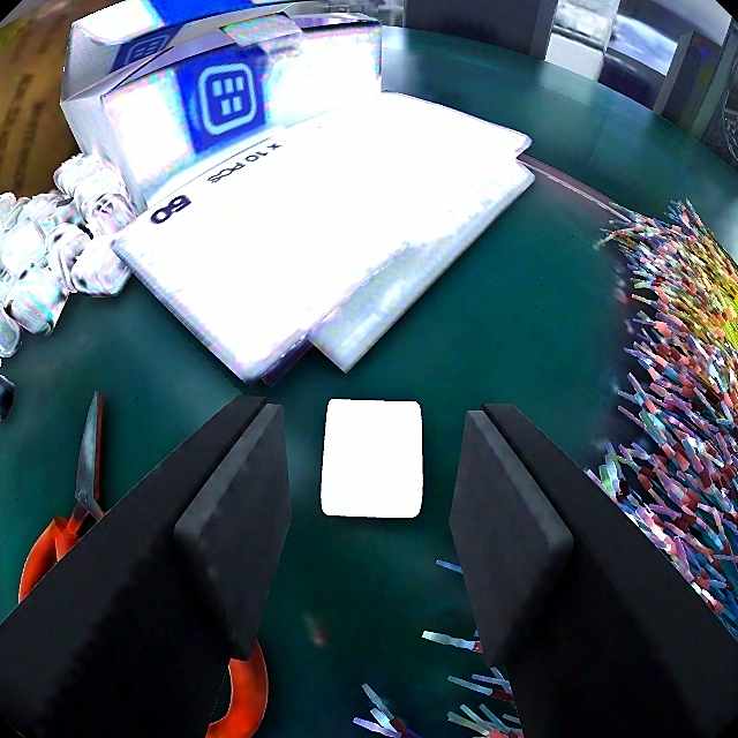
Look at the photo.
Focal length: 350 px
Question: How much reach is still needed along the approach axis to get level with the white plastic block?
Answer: The along-axis distance from the fingertips to the white plastic block works out to 0.9 centimeters.

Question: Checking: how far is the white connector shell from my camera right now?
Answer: The white connector shell lies at roughly 11.0 centimeters from the camera.

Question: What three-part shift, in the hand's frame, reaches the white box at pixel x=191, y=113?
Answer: Reaching the white box means the fingers travel 8.4 centimeters left, 12.0 centimeters up and 8.3 centimeters forward.

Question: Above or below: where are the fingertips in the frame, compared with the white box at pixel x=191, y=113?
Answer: In the frame, the fingertips are below the white box at pixel x=191, y=113.

